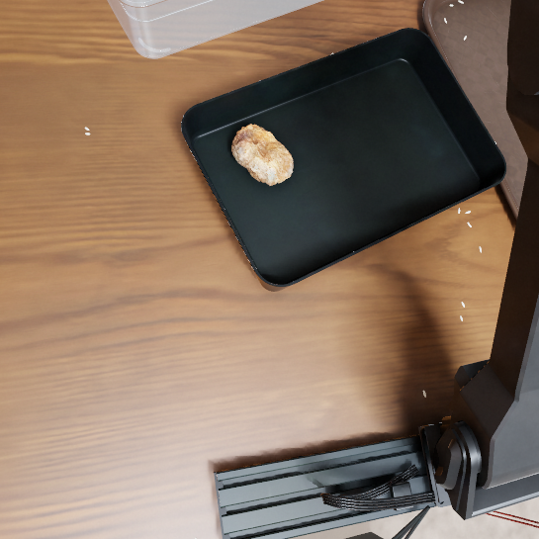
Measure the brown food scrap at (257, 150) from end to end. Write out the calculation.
Actual size ≈ 6.1 cm
Edge pixels: (238, 131), (285, 178)
Size in the image = √((285 - 238)² + (178 - 131)²) = 66 px
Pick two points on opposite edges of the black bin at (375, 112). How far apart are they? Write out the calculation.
Actual size ≈ 26.9 cm
Edge pixels: (219, 206), (461, 88)
Size in the image = √((461 - 219)² + (206 - 88)²) = 269 px
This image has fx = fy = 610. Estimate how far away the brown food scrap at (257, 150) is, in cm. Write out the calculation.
Distance from the camera = focal length × actual size / size in the image = 610 × 6.1 / 66 = 56.4 cm
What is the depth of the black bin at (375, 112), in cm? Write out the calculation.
Distance from the camera = focal length × actual size / size in the image = 610 × 26.9 / 269 = 61.0 cm
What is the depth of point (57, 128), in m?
0.556
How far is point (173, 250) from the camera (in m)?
0.548
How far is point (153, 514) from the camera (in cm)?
48.7
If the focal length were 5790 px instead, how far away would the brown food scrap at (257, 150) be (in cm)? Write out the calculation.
Distance from the camera = focal length × actual size / size in the image = 5790 × 6.1 / 66 = 535.1 cm
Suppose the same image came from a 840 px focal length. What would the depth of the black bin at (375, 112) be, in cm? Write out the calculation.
Distance from the camera = focal length × actual size / size in the image = 840 × 26.9 / 269 = 84.0 cm
